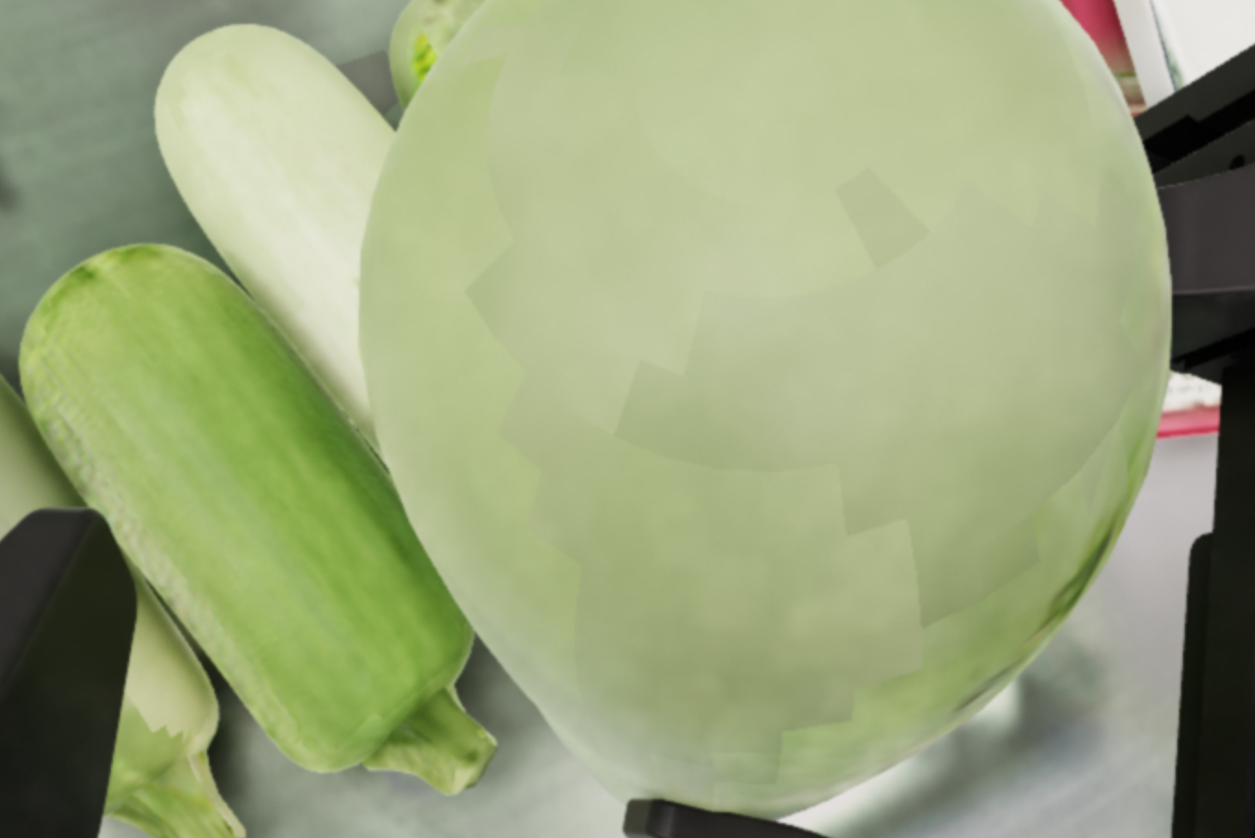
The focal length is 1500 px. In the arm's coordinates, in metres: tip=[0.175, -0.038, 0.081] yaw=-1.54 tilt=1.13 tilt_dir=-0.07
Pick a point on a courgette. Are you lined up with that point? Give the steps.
Courgette: pixel (283, 478)
Going straight down, the gripper lands at: (554, 728)
Gap right in the picture ≈ -0.059 m
Gap up in the picture ≈ 0.086 m
Picture right, in the arm's axes = (cos(yaw), sin(yaw)) = (cos(-1.54), sin(-1.54)) = (0.031, -1.000)
Picture up, in the arm's axes = (-sin(yaw), cos(yaw)) = (1.000, 0.031)
Move = gap right × picture right + gap up × picture up = -0.059 × (0.031, -1.000) + 0.086 × (1.000, 0.031) = (0.084, 0.062) m
Goal = tip + move = (0.175, -0.038) + (0.084, 0.062) = (0.259, 0.024) m
Length of the move = √(0.084² + 0.062²) = 0.104 m
Lined up (within 0.02 m)? 0.104 ≥ 0.02, so no
